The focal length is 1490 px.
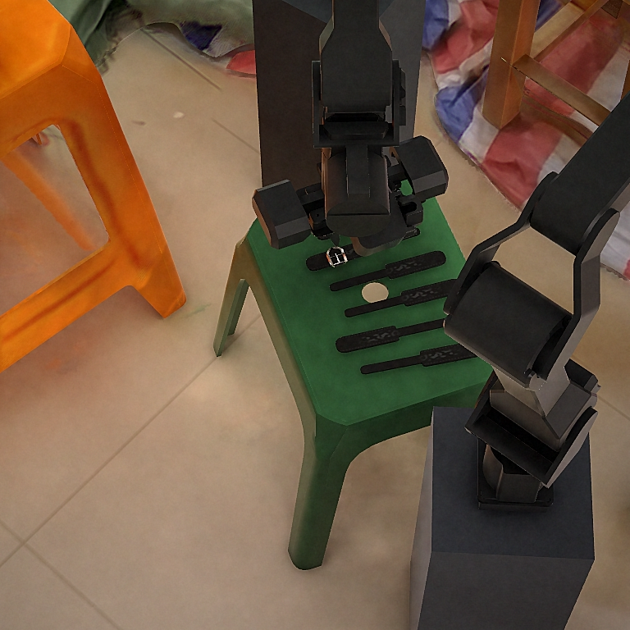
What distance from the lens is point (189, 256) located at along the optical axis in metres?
1.901

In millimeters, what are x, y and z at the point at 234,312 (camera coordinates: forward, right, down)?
(1722, -93, -3)

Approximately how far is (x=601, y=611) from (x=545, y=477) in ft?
1.685

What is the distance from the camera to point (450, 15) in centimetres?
204.2

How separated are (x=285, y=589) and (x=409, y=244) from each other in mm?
416

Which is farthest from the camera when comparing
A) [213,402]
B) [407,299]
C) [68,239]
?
[68,239]

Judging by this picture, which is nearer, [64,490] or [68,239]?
[64,490]

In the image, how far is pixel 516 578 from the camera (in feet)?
4.365

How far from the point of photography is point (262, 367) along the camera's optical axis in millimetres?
1820

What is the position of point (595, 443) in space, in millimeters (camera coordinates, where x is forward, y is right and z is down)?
(1768, 332, 152)

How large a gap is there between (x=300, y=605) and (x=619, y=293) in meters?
0.570

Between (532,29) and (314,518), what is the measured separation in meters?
0.685

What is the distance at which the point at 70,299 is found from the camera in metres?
1.705

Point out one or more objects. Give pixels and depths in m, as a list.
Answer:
- strap (425, 295): 1.541 m
- orange plastic stool (108, 170): 1.607 m

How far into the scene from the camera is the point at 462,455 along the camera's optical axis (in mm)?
1331

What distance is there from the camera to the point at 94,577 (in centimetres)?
168.4

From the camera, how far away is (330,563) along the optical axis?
169.2 centimetres

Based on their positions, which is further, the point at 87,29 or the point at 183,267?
the point at 87,29
